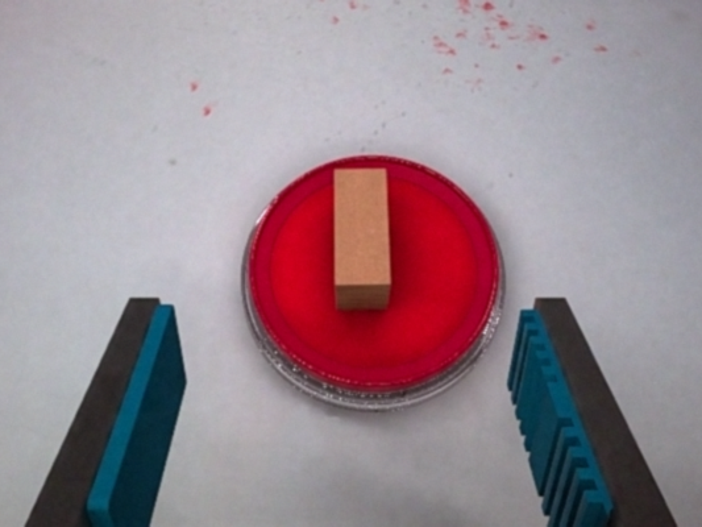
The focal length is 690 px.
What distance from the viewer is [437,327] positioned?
0.656 feet

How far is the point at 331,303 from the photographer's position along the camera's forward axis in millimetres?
202

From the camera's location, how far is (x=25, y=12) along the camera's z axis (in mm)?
264

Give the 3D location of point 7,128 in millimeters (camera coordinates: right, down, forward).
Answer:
(-123, -48, 244)

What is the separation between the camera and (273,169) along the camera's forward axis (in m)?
0.237

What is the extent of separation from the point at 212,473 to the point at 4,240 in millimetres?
105

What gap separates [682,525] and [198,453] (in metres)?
0.137

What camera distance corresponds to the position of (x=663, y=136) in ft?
0.787

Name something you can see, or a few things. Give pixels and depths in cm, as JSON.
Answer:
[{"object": "wooden block stamp", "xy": [362, 196], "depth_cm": 19.0}]

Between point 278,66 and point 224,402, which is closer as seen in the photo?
point 224,402

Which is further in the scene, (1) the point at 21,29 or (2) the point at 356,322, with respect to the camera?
(1) the point at 21,29

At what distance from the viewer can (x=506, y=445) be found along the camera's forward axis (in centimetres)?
20.0

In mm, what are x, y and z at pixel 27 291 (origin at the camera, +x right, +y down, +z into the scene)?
(-104, 9, 220)

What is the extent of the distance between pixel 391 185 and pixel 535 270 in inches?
2.11

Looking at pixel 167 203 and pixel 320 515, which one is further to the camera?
pixel 167 203

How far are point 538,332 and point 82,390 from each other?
14.3 centimetres

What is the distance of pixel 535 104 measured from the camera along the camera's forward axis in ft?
0.807

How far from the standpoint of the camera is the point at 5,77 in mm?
252
